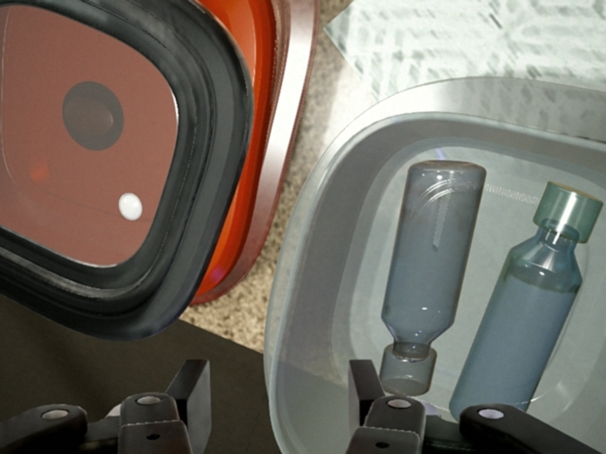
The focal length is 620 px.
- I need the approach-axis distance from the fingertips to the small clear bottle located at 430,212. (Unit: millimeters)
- 87 millimeters
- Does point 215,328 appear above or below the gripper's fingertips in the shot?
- above
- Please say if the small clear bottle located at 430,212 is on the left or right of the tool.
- right
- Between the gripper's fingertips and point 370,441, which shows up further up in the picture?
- the gripper's fingertips
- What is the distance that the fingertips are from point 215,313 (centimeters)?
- 16.6 centimeters
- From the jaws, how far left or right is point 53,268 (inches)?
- 4.5 inches left
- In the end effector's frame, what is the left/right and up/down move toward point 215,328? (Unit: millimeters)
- 42 millimeters left, then 18 millimeters down
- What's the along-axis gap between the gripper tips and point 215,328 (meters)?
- 0.161 meters
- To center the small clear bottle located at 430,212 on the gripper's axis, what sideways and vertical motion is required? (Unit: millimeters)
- 61 millimeters right, then 50 millimeters up
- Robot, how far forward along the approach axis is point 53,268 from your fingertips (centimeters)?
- 11.8 centimeters
